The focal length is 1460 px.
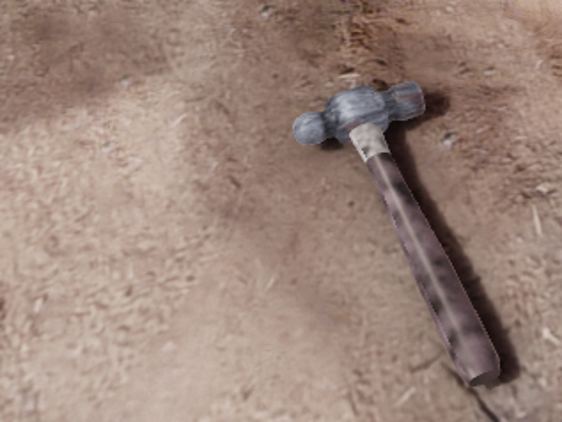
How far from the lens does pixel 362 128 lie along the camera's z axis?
3.338 feet

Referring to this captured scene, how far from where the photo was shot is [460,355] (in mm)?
912

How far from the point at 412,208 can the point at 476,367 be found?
12.7 centimetres

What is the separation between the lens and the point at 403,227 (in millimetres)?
969

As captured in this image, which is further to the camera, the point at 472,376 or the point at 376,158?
the point at 376,158

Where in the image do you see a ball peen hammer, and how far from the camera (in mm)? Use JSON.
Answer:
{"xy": [364, 112], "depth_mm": 1017}

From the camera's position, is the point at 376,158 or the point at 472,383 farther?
the point at 376,158

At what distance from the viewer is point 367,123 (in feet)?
3.346

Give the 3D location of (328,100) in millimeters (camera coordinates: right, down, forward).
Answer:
(34, -78, 1031)

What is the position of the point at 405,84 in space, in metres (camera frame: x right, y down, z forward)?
(0.088, -0.090, 1.035)

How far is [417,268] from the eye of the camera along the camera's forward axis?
0.951 metres

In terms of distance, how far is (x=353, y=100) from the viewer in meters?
1.023

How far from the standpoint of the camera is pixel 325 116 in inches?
40.25

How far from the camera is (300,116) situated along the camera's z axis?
1025mm

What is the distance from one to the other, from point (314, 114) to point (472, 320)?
19.5 cm

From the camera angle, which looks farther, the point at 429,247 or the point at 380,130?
the point at 380,130

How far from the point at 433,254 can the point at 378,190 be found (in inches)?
2.68
